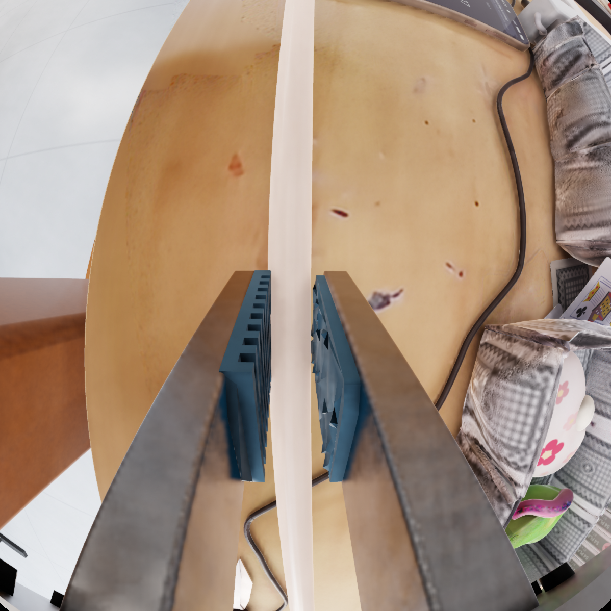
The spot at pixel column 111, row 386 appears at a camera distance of 12.9 centimeters.
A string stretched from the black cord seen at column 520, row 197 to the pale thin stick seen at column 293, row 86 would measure 14.4 centimeters.
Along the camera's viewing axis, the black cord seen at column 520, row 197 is 13.1 centimeters out.
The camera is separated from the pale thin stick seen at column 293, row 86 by 6.5 centimeters.
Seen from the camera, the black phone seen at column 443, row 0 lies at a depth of 11.4 centimeters.
